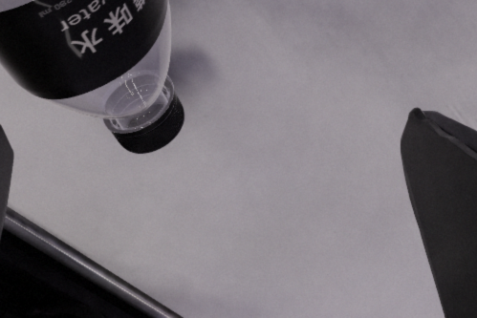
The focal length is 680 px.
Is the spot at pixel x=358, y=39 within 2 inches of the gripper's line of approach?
no

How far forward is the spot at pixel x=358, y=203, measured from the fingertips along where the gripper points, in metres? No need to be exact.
0.08 metres

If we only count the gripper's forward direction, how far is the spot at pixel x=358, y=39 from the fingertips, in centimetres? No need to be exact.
11 centimetres

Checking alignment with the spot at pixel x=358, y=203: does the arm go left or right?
right

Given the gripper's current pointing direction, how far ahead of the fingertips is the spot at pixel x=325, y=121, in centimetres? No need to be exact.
10 centimetres

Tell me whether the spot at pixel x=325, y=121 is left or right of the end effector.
right

